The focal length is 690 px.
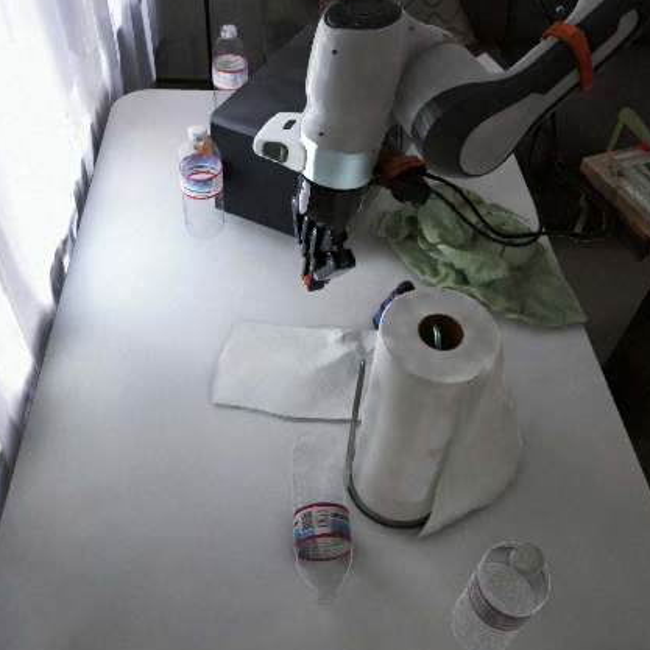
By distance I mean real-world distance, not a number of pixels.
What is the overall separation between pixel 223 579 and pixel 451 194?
678 mm

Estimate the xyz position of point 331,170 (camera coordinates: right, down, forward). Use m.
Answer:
(0.006, -0.158, 0.698)

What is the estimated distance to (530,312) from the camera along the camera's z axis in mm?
1059

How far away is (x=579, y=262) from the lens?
224.4 cm

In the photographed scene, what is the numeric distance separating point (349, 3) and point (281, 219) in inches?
19.76

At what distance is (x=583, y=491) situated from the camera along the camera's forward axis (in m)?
0.88

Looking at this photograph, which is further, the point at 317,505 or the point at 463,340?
the point at 317,505

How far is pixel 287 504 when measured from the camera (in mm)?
839

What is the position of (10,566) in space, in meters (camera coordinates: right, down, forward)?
(-0.350, 0.268, 0.770)

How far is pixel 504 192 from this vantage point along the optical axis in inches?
49.43

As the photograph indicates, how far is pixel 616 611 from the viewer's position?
783mm

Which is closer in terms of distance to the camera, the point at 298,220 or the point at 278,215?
the point at 298,220

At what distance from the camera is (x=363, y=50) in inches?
23.86

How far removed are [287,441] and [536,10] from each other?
1970mm

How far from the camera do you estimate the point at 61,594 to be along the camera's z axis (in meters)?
0.76

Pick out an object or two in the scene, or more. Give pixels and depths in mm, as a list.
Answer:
- white paper towel roll (420, 448): 692 mm
- upright water bottle (491, 628): 673 mm
- clear plastic bottle (323, 522): 758 mm
- white paper towel sheet (287, 359): 971 mm

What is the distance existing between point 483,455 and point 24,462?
0.56 meters

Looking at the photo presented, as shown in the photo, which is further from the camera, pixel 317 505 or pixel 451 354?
pixel 317 505
